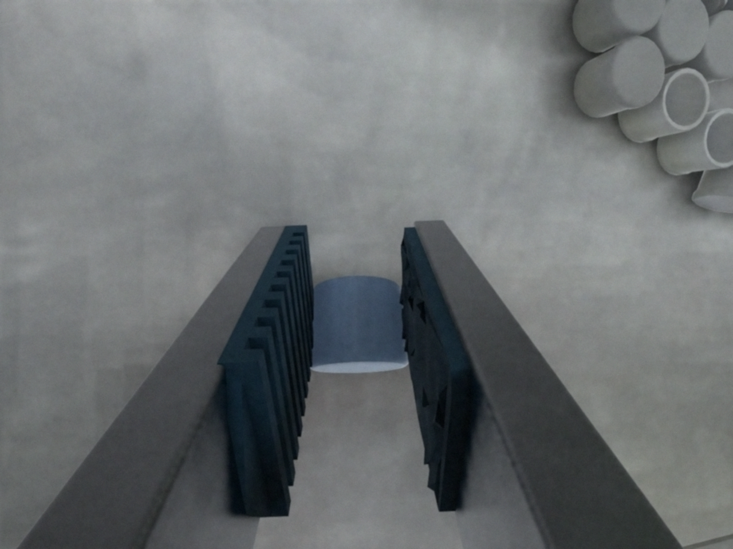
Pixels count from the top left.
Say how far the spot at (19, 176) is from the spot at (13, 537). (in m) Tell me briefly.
Approximately 0.105 m.
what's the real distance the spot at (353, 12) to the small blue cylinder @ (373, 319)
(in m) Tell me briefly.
I get 0.096 m.
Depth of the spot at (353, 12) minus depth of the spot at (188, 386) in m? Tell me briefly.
by 0.080 m
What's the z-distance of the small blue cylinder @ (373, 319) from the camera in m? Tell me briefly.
Depth: 0.073 m.
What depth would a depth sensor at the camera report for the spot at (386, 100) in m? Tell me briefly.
About 0.120 m.
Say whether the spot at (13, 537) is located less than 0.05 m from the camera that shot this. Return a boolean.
False
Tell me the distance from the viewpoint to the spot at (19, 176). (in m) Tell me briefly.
It's about 0.102 m away.
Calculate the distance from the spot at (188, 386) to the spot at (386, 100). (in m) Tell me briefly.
approx 0.109 m
